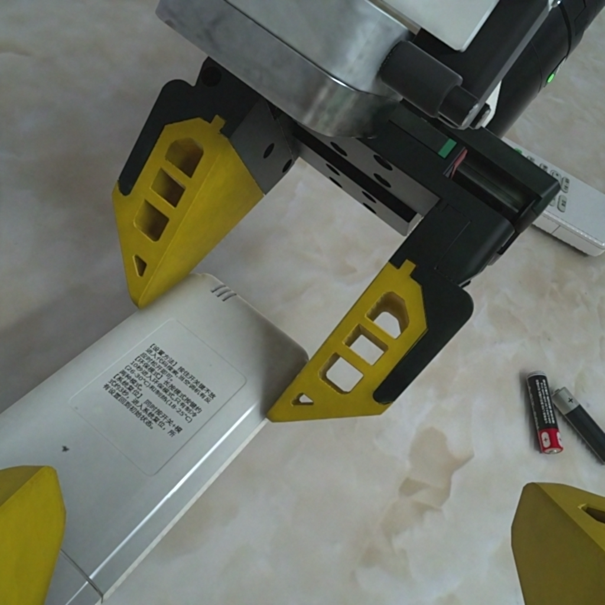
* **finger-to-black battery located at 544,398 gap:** 24.7 cm.
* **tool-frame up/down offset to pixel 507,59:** Up by 5.9 cm.
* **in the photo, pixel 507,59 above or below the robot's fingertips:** Above.
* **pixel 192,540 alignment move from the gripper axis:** Left by 3.9 cm / down by 11.4 cm.
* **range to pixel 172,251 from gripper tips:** 10.9 cm.
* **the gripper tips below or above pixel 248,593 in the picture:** Above.
